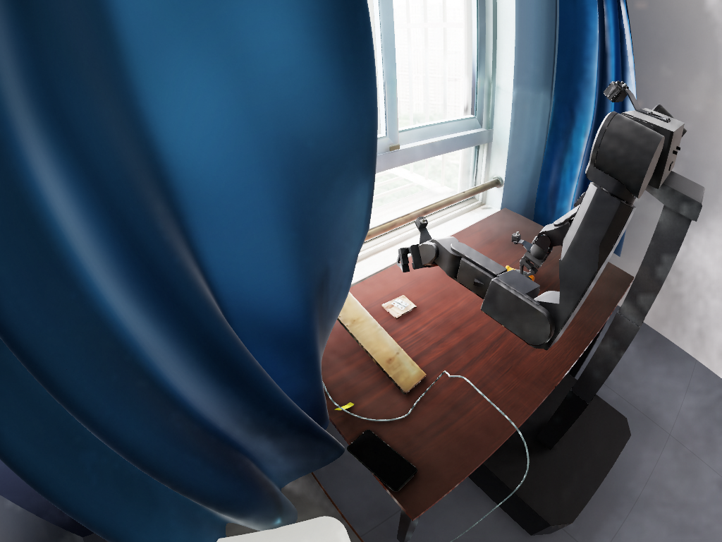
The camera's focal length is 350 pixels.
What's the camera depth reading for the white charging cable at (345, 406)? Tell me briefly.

It's about 0.800m away.

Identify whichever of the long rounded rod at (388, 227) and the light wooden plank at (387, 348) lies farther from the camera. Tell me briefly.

The long rounded rod, I'd say.

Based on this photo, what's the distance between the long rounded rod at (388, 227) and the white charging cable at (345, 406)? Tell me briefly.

roughly 0.619m

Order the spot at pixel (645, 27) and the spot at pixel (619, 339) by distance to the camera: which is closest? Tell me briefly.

Closer: the spot at pixel (619, 339)

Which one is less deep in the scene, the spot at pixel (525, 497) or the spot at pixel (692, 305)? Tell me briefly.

Should be the spot at pixel (525, 497).

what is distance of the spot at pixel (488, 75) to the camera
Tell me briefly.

The camera is 1.220m from the spot at pixel (488, 75).

